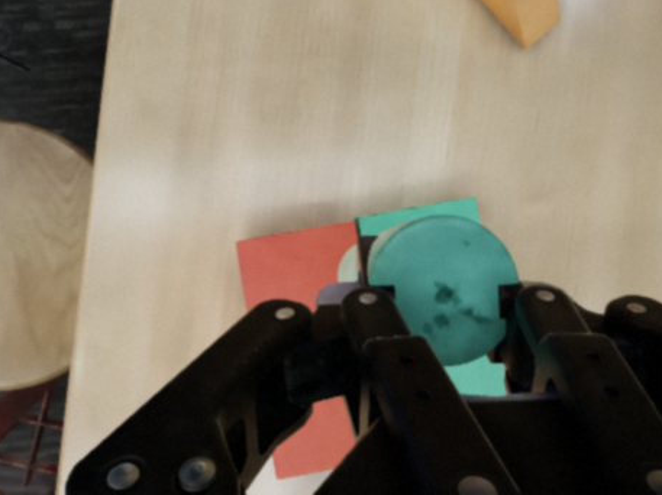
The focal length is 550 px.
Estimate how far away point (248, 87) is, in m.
0.370
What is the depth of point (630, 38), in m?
0.382
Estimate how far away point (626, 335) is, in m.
0.117
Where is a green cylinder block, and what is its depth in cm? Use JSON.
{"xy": [459, 267], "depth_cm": 13.5}
